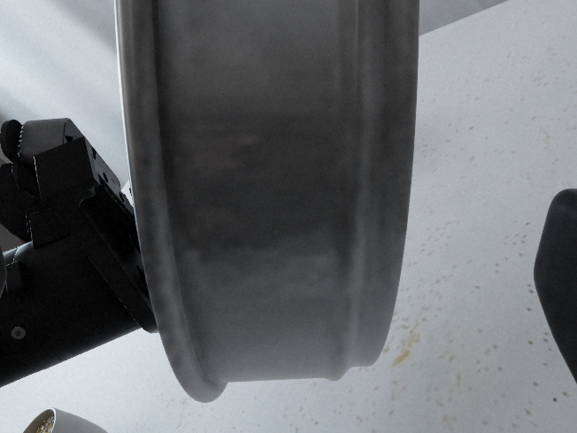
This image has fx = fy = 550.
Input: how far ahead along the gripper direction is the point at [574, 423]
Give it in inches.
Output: Roughly 4 in
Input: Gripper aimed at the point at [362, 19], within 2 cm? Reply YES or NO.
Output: NO
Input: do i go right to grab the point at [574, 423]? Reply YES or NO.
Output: YES
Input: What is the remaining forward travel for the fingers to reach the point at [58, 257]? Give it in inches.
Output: Roughly 4 in
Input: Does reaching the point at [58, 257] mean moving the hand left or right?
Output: Left
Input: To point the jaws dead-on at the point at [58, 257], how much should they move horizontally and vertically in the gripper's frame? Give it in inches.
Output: Left by 4 in, then down by 3 in
